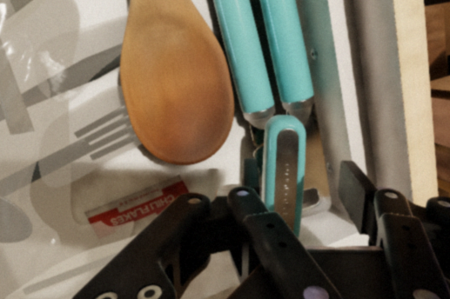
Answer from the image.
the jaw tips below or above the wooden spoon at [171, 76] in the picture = below
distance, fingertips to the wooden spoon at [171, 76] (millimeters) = 97
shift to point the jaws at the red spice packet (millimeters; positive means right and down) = -90, +34
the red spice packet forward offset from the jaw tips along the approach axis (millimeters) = 36
